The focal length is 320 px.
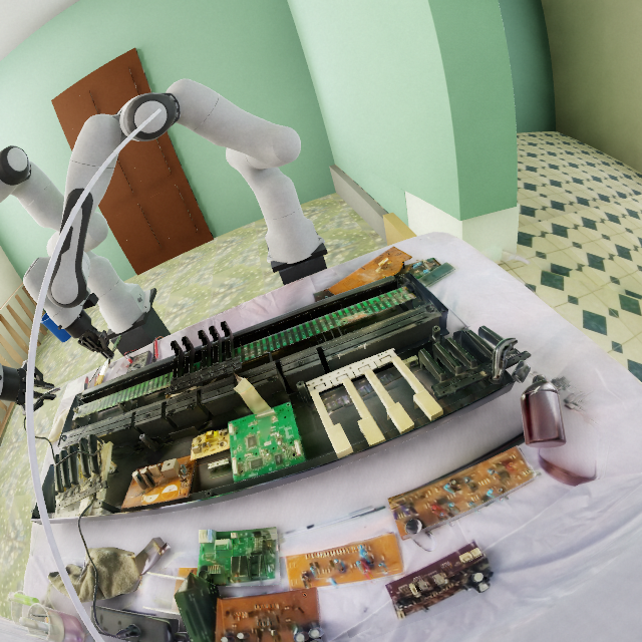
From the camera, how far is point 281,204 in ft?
2.664

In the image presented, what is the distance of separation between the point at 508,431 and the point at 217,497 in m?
0.434

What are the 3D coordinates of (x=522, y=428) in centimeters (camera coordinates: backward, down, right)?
(-39.8, 16.4, 30.6)

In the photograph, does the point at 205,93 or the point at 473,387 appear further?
the point at 205,93

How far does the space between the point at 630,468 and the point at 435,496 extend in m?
0.318

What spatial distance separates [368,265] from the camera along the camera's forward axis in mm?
778

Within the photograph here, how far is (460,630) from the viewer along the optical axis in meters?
0.183

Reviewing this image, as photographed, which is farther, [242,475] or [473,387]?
[473,387]

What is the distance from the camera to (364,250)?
205.0 centimetres

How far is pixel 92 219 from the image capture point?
2.281 ft

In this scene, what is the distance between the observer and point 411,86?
102.9cm

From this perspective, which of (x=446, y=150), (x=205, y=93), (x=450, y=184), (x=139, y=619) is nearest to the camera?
(x=139, y=619)

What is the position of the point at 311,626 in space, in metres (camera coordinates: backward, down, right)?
(-0.264, 0.377, -0.012)

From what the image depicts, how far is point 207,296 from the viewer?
2176 mm

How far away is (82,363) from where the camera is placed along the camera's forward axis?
6.724 feet

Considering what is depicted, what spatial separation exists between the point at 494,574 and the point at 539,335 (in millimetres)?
433

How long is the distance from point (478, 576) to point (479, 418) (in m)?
0.241
